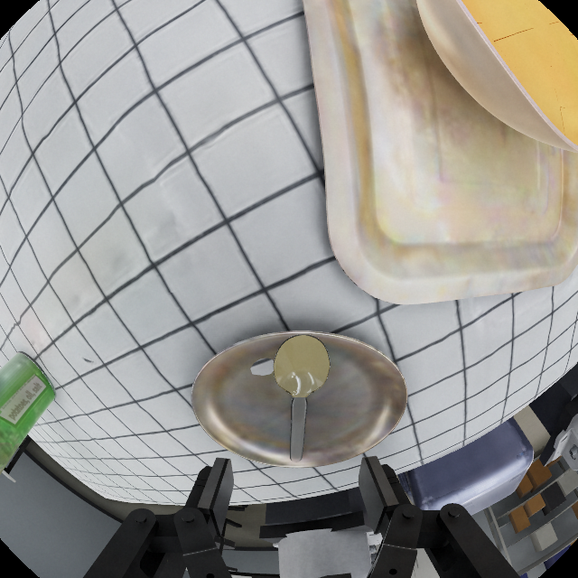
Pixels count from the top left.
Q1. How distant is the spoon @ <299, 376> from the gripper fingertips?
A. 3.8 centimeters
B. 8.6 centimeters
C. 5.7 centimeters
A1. C

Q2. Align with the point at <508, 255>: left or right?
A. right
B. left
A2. A

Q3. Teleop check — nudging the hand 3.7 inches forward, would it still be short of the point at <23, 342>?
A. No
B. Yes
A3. A

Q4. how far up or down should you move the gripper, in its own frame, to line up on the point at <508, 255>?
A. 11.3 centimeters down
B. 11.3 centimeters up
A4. B

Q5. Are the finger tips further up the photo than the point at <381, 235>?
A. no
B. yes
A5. A

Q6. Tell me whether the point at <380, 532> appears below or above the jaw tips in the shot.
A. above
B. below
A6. B

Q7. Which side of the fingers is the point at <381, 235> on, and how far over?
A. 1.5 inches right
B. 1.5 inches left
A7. A

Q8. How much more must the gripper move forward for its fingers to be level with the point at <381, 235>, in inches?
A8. 0.5 inches

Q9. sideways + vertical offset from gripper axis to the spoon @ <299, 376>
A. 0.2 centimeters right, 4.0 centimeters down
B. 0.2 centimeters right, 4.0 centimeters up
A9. B

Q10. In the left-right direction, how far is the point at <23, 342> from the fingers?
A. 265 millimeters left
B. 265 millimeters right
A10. A

